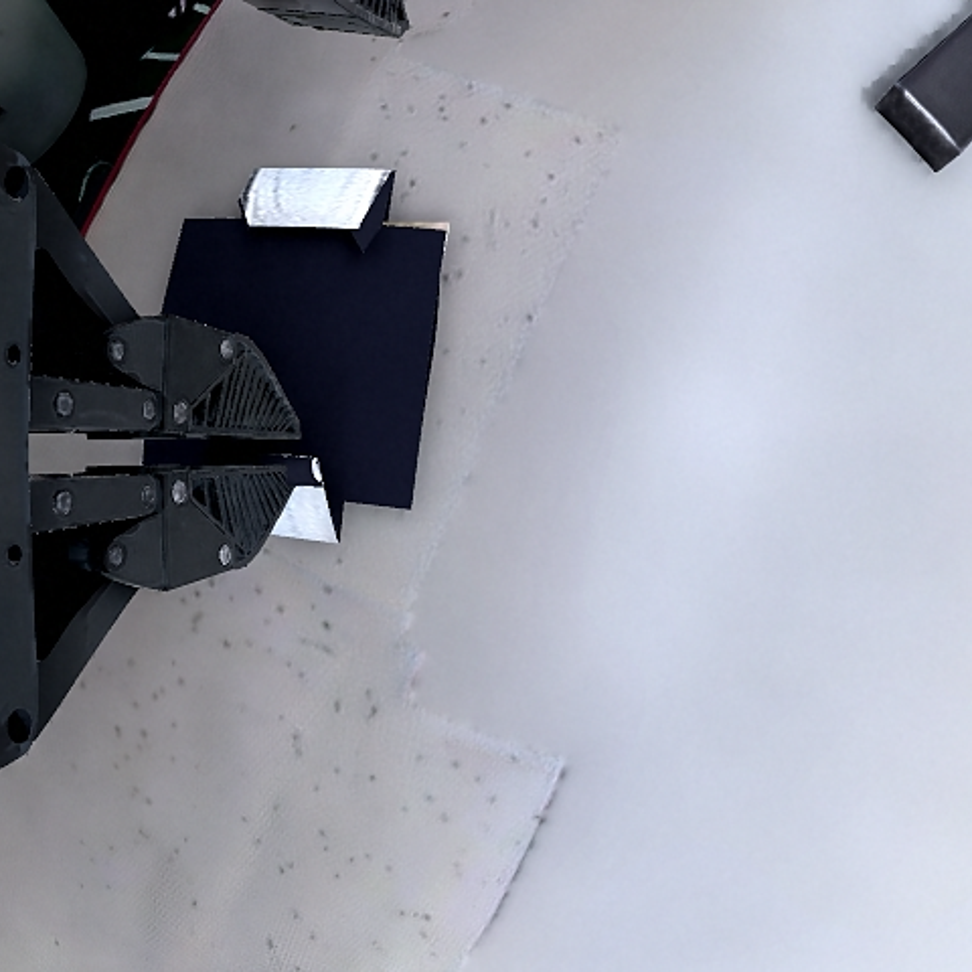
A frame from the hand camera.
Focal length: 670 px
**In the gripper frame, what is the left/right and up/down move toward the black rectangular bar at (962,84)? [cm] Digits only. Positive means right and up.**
27.4, 17.5

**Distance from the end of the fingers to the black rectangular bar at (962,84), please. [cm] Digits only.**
33.1

